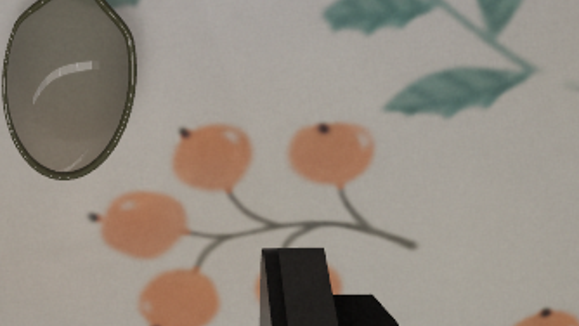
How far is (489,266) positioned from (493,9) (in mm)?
75

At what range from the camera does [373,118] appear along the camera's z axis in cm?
31.6

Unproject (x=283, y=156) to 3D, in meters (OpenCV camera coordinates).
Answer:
(-0.002, -0.002, 0.321)

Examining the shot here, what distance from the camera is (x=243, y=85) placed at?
30.9cm

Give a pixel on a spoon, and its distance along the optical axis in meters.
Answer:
[85, 40], 0.300 meters

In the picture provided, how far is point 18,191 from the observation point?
12.74 inches

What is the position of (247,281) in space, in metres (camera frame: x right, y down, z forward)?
(-0.011, 0.031, 0.342)

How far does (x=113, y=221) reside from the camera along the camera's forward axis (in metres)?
0.33

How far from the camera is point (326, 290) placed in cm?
13.5

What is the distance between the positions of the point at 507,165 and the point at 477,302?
0.04 meters

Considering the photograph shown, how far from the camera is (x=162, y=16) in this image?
0.977 ft

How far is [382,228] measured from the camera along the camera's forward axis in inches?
13.15

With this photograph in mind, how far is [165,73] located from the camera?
1.005 feet
